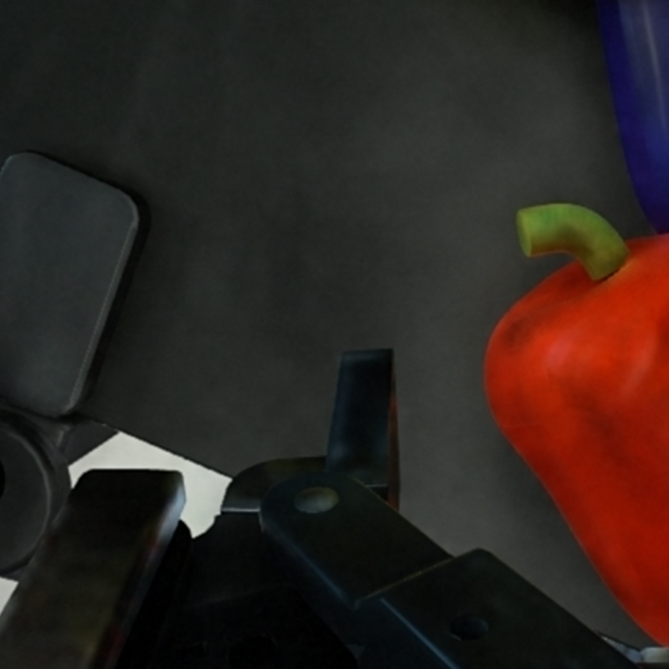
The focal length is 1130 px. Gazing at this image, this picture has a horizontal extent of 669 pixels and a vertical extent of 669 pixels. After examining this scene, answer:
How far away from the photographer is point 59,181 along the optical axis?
208mm

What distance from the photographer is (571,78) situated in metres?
0.204

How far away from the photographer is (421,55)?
0.677 feet

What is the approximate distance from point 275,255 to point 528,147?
5.2 centimetres

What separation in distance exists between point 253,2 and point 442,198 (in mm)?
51

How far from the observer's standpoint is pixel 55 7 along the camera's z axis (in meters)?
0.214

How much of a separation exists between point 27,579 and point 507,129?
136mm

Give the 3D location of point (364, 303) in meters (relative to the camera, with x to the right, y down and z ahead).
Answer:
(0.006, -0.006, 0.213)

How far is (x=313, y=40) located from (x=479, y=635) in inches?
5.61

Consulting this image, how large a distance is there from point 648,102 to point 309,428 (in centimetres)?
8.7

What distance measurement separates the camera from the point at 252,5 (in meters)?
0.209

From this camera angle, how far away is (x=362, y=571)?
0.341ft

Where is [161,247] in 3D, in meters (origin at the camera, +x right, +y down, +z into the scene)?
(-0.033, -0.017, 0.217)

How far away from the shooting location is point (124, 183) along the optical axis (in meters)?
0.216

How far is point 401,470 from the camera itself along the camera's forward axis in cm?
21.6

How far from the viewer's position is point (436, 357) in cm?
21.3

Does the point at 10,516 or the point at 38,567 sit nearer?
the point at 38,567

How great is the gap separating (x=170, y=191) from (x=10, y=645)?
135mm

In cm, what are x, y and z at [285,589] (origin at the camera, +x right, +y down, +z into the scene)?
(-0.5, 2.5, 11.3)
